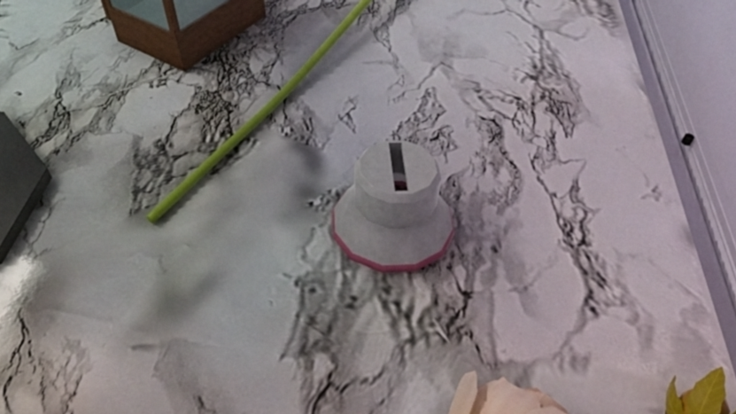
(1) Wider than 100 mm? I mean the white flared cylinder. Answer yes or no.
Solution: No.
(2) Could you estimate how far the white flared cylinder is from the camera?
Solution: Roughly 311 mm.
